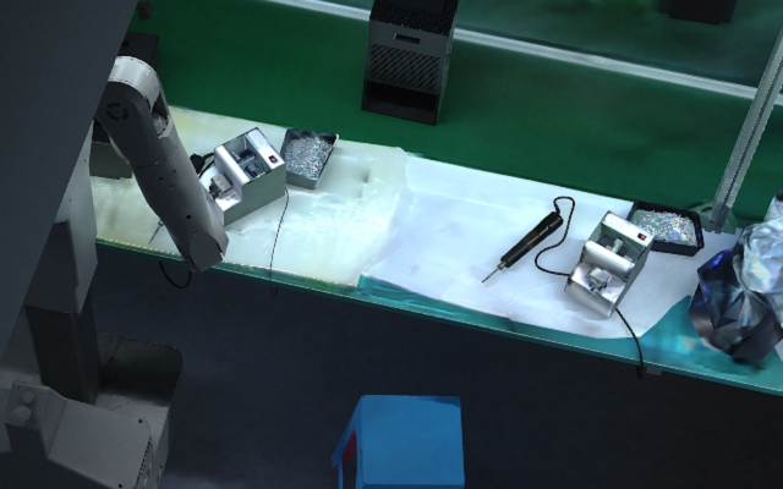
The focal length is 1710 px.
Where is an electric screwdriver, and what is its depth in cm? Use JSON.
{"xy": [532, 238], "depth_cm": 410.5}
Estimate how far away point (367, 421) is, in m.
4.156
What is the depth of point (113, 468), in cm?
414.0
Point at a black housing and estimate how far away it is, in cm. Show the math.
Location: (395, 73)
Edge pixels: (365, 51), (448, 63)
Apparent span = sqrt((448 - 365)^2 + (63 - 51)^2) = 84 px
True span ≈ 20.5 cm
Distance = focal length * true span / apparent span = 1710 * 20.5 / 84 = 417.3 cm
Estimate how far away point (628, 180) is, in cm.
430.1
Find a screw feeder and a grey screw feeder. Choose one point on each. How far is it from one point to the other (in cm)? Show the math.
Screw feeder: pixel (630, 248), depth ≈ 402.3 cm
Grey screw feeder: pixel (228, 175), depth ≈ 405.7 cm
Gap in the image plane ≈ 96.6 cm
Depth gap = 405.7 - 402.3 = 3.4 cm
Distance = sqrt(gap in the image plane^2 + depth gap^2) = sqrt(96.6^2 + 3.4^2) = 96.7 cm
